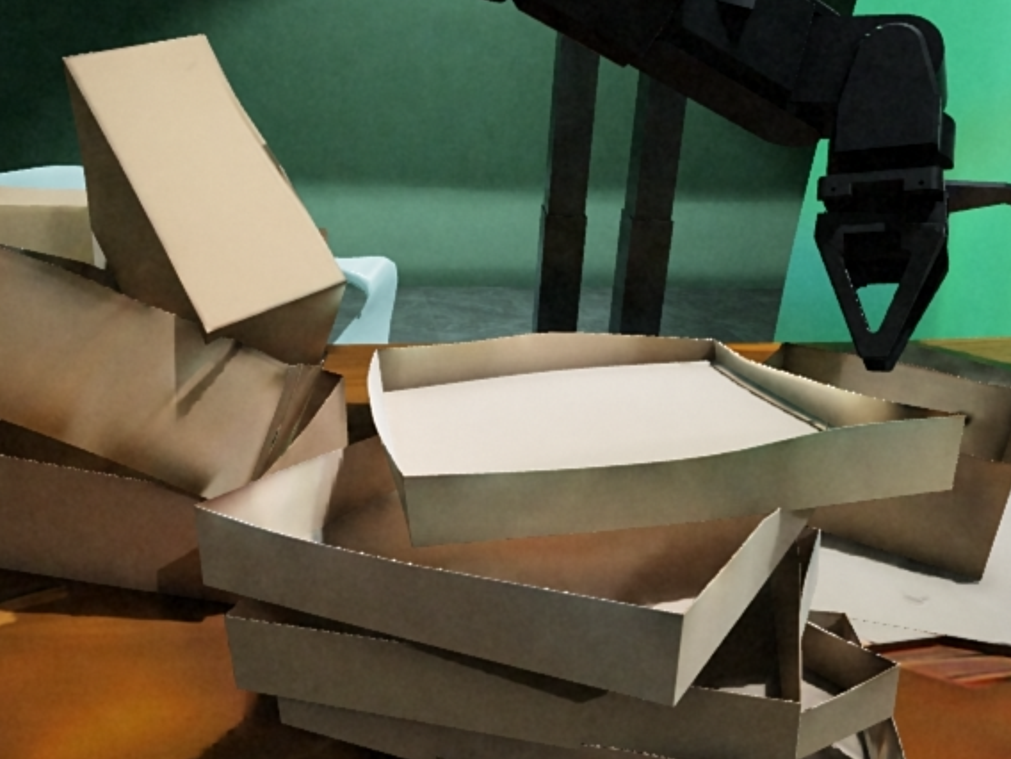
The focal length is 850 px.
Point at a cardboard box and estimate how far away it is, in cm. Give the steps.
Position in the image: (212, 435)
Endpoints: (93, 454), (148, 304)
Span in the image = √((148 − 93)² + (454 − 304)²) = 160 px
True span ≈ 7.1 cm
Distance = focal length × true span ÷ span in the image = 850 × 7.1 ÷ 160 = 37.7 cm
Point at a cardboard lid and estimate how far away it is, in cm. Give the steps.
Position in the image: (679, 428)
Endpoints: (382, 448), (902, 403)
Span in the image = √((902 − 382)² + (448 − 403)²) = 522 px
True span ≈ 16.5 cm
Distance = focal length × true span ÷ span in the image = 850 × 16.5 ÷ 522 = 26.9 cm
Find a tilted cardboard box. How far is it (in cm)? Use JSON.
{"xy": [162, 236], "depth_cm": 37.4}
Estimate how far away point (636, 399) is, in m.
0.32
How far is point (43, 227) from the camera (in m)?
0.59
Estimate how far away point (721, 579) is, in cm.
19.2
